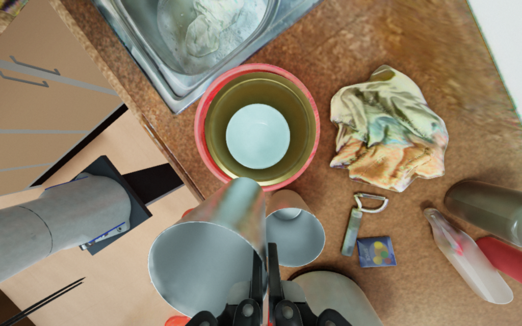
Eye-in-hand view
gripper move toward the cloth towel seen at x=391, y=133 = 24.4 cm right; 6.3 cm up; 20.9 cm forward
the dark canister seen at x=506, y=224 forward separation from the fingertips along the approach axis = 12.3 cm
the blue packet fingertip range = 40.5 cm
the dark canister left/right from fingers = 39.9 cm right
